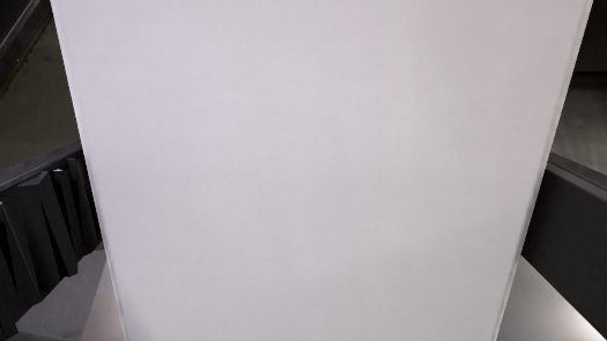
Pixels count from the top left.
In the real scene, the point at (104,19) and the point at (175,246) are separated by 4.0 centimetres, point to point.
Seen from the camera, the point at (104,19) lies at a depth of 5.0 centimetres.
The photo places the point at (24,335) at a depth of 44.2 centimetres.
The Euclidean distance from the point at (332,287) to the point at (135,291) measures 4.0 centimetres.
From where the picture was taken, the point at (414,299) is about 6.7 centimetres away.
From the viewpoint of this photo, the point at (135,291) is 6.8 centimetres away.
The camera sees the point at (175,246) at a depth of 6.4 centimetres.
The camera is separated from the point at (332,287) by 6.7 centimetres.
